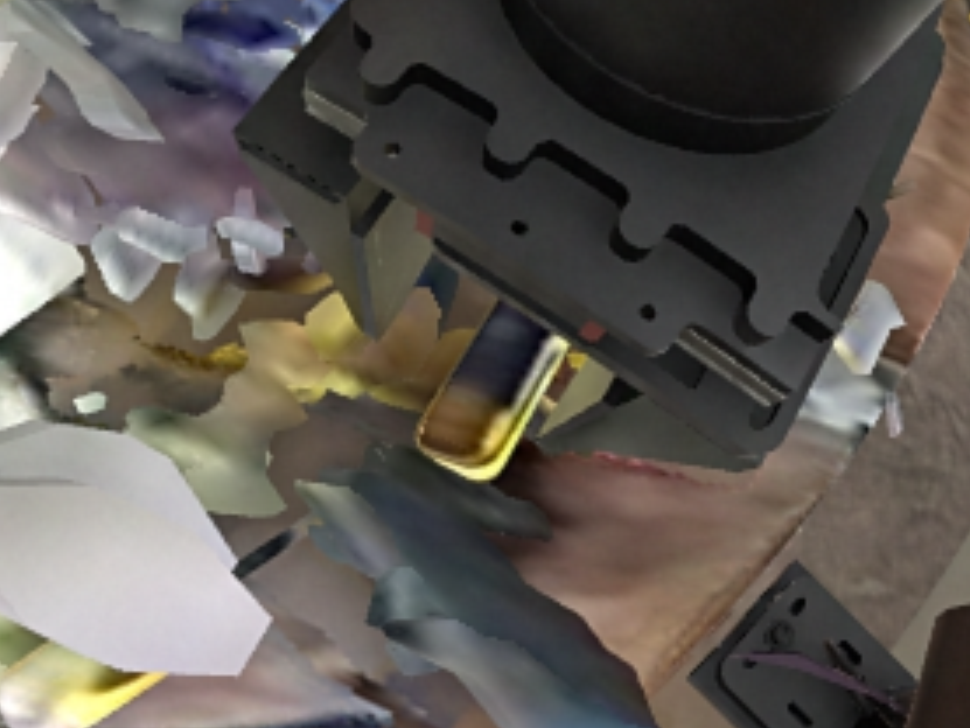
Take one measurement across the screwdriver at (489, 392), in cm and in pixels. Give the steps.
Physical span ~ 2.2 cm
Endpoints: (451, 370), (529, 416)
Span in pixels = sqrt((529 - 451)**2 + (416 - 370)**2) = 91 px
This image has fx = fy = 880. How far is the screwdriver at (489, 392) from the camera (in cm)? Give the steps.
Depth = focal length * physical span / span in pixels = 880 * 2.2 / 91 = 21.3 cm
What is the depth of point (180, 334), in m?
0.240
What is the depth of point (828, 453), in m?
0.226
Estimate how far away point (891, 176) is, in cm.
13.6
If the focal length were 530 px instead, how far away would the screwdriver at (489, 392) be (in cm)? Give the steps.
Depth = focal length * physical span / span in pixels = 530 * 2.2 / 91 = 12.8 cm
